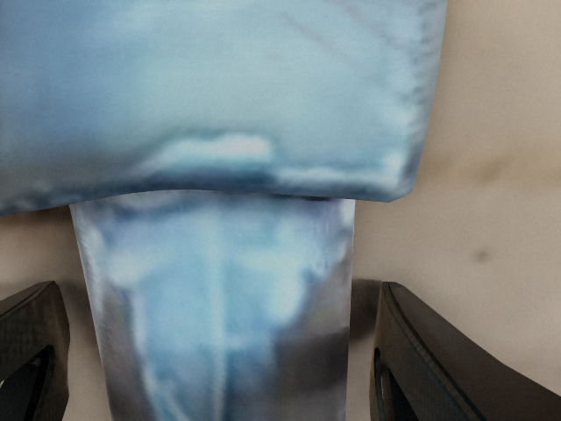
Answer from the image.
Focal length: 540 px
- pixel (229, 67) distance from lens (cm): 5.7
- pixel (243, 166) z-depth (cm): 6.1
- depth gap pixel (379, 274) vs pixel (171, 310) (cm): 2.5
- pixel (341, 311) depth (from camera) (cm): 7.9
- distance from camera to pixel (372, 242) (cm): 9.9
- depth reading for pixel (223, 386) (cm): 8.3
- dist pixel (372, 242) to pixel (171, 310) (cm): 4.0
